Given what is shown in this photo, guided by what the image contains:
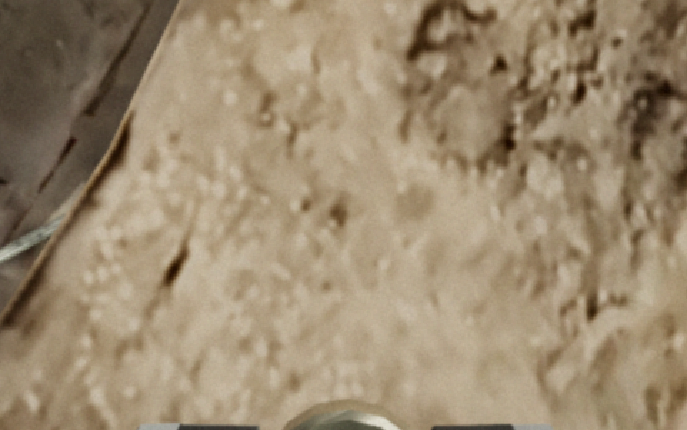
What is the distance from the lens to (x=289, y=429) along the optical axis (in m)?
0.094

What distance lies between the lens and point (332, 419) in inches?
3.65

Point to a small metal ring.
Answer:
(309, 425)

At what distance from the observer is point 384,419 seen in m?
0.093

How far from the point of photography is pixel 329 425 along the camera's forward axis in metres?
0.092

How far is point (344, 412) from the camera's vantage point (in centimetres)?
9.3

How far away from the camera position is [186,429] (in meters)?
0.089

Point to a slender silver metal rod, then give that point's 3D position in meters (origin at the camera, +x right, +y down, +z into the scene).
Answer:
(52, 225), at (-0.211, 0.007, 0.529)

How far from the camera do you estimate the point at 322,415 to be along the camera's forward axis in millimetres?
93

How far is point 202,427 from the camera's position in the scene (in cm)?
8.9
